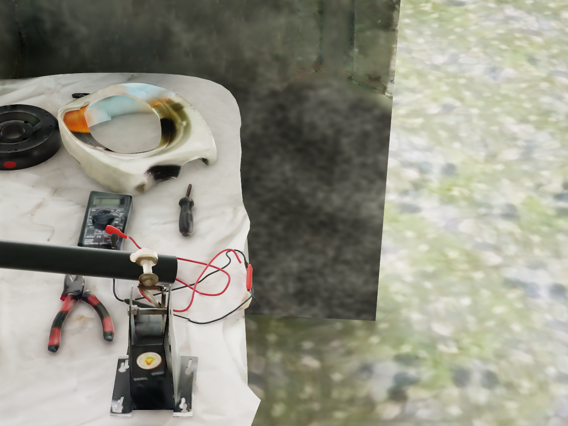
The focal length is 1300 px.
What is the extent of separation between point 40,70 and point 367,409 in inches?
37.48

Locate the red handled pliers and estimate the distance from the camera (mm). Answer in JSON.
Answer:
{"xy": [76, 294], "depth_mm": 1891}

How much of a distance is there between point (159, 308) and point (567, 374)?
133.4 centimetres

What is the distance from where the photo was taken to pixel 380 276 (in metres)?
3.004

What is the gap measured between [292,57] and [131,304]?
0.952 meters

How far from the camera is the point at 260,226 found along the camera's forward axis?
274.4cm

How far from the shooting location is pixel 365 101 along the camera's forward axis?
8.296ft

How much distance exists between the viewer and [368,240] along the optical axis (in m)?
2.743

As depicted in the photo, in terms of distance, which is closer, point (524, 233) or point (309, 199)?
point (309, 199)

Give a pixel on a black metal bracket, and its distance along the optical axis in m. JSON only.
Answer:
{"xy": [161, 390], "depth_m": 1.710}

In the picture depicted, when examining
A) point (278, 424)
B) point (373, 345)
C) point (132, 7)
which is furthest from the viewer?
point (373, 345)

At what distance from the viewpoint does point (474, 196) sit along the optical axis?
324.9 cm

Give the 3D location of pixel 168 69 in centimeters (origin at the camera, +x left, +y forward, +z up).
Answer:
(22.4, 251.8, 27.8)

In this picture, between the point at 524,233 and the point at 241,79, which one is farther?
the point at 524,233

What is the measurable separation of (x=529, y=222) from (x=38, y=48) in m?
1.305

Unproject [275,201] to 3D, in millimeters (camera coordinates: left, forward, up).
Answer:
(17, 2699, 24)

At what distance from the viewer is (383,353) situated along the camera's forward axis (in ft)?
9.194

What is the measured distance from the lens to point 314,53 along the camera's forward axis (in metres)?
2.470

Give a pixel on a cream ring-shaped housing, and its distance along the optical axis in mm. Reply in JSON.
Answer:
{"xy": [191, 127], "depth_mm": 2184}

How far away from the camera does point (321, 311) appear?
2.879 m

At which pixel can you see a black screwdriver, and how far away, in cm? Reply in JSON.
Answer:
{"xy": [185, 203], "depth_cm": 206.2}
